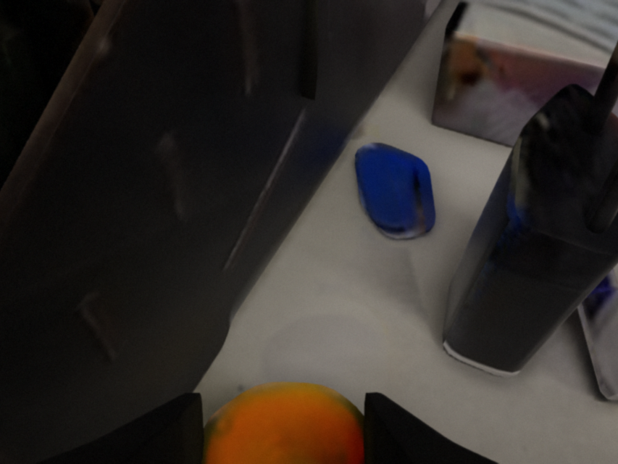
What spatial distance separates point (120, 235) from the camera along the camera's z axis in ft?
0.315

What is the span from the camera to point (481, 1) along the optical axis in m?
0.186

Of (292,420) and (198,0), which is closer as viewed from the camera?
(198,0)

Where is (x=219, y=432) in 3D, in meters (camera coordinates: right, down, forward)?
(-0.016, 0.035, 0.114)

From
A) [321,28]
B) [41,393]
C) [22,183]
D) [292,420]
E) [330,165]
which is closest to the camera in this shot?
[22,183]

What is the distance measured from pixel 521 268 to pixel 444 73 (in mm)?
88

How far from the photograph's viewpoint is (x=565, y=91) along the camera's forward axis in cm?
12.9

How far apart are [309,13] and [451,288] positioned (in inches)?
3.05

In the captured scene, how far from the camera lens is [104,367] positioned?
0.108m

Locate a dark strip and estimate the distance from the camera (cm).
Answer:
(311, 76), 13.7 cm

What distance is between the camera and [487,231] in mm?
130

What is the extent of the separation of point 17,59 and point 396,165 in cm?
12.7

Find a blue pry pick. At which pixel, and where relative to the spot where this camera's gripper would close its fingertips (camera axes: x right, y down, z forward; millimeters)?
(386,201), offset (26, -42, 72)

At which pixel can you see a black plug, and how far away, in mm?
(586,168), 118 mm

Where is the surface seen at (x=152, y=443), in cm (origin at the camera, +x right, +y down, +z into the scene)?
(-1.9, 2.6, 8.0)

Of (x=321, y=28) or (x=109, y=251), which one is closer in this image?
(x=109, y=251)

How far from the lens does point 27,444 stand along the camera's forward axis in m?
0.096

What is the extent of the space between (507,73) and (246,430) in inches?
4.81

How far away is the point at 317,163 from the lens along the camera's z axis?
0.571 ft

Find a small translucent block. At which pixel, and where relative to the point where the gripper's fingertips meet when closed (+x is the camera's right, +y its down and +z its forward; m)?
[612,344], offset (0.072, -0.008, 0.033)

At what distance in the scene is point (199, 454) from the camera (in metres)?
0.109
